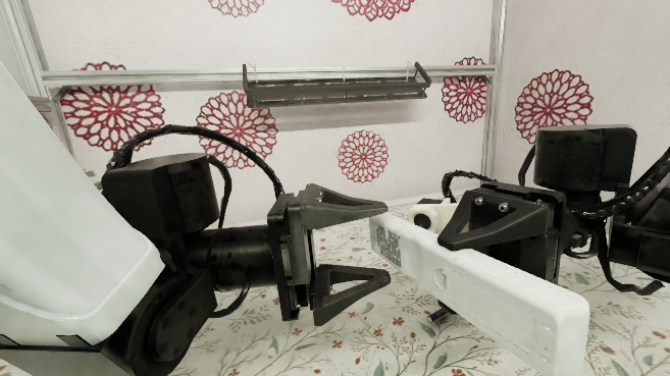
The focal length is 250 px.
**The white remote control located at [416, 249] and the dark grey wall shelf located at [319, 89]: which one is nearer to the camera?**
the white remote control

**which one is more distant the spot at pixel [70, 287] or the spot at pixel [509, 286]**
The spot at pixel [509, 286], by depth.

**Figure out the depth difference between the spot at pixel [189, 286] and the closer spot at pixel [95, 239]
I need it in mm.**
It's 50 mm deeper.

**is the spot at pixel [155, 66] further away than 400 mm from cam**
yes

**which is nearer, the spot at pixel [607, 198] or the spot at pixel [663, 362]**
The spot at pixel [663, 362], I think.

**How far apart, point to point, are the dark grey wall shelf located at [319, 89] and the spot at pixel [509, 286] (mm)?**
The distance is about 554 mm.

